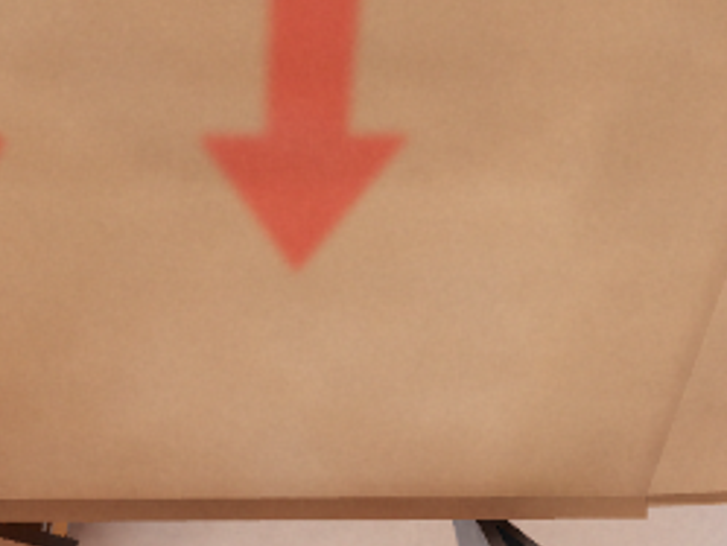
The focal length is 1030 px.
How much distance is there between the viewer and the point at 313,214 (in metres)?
0.110

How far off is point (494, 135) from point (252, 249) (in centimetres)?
2.7

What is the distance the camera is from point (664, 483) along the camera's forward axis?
13.8 centimetres

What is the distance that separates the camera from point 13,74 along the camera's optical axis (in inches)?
3.83

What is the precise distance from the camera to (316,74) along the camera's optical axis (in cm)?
10.2

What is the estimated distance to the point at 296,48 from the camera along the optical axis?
0.100m

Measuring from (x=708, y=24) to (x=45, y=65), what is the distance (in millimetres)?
62

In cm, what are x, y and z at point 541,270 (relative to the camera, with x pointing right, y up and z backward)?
(1.9, 0.0, -11.7)

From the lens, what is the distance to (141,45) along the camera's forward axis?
98mm

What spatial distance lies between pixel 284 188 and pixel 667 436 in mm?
60

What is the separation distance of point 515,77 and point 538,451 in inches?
1.97

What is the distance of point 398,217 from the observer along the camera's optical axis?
0.111m

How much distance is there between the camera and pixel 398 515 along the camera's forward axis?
13.4 centimetres

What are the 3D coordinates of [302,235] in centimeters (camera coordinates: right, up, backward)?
(-0.7, 0.4, -11.1)

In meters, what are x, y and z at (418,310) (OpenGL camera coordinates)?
(0.006, -0.004, -0.118)

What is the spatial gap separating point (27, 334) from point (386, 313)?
4.1 centimetres

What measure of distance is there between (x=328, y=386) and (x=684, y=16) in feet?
0.175

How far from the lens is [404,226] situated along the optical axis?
0.112 m
